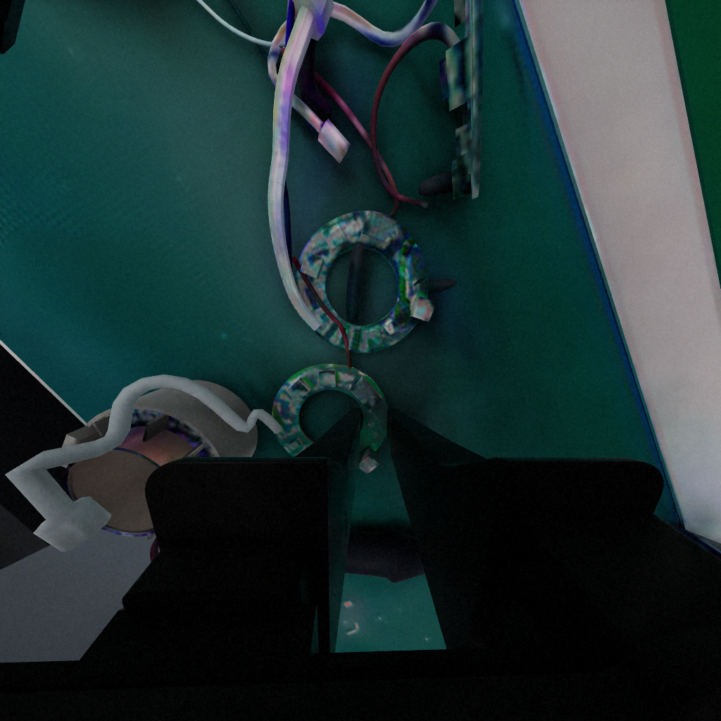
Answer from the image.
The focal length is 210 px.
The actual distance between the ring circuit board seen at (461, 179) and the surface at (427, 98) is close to 4.2 centimetres.
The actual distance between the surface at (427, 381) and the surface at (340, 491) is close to 7.2 centimetres.
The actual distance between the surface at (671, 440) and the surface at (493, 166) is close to 17.0 centimetres.
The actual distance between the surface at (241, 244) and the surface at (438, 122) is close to 9.2 centimetres.
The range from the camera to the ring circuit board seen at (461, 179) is 6.8 centimetres.
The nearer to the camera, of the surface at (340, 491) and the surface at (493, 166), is the surface at (340, 491).
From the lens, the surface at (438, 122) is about 8.0 centimetres away.
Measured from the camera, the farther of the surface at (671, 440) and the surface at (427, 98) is the surface at (671, 440).
